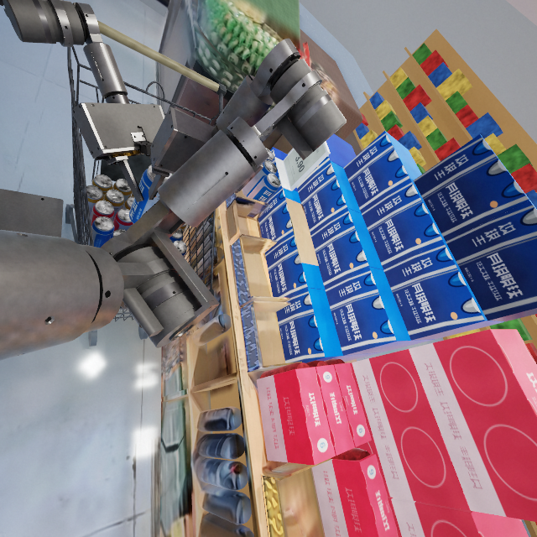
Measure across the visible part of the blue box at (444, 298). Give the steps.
True span ~ 21.1 cm
Edges: (425, 249), (458, 332)
Span in pixels = sqrt((458 - 425)**2 + (332 - 249)**2) = 89 px
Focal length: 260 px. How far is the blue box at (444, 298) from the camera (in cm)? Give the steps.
Depth = focal length * true span / span in pixels = 260 * 21.1 / 89 = 61.6 cm
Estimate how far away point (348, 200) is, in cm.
82.6
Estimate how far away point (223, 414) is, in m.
0.774
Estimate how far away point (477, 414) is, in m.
0.509
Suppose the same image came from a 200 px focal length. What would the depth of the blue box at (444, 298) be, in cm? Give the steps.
Depth = focal length * true span / span in pixels = 200 * 21.1 / 89 = 47.4 cm
